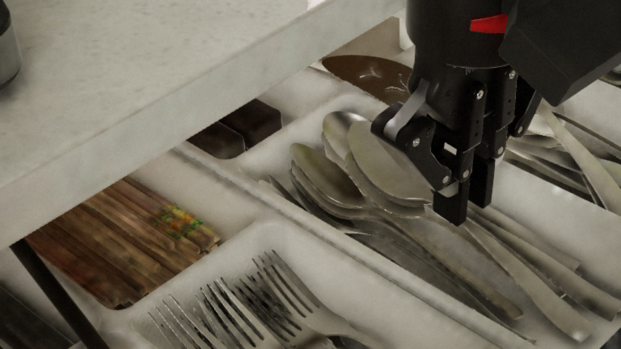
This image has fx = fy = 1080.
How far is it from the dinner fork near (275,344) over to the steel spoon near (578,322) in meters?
about 0.177 m
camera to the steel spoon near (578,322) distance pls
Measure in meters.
about 0.630 m
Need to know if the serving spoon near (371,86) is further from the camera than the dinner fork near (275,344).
yes
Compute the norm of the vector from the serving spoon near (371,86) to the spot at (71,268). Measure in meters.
about 0.240 m
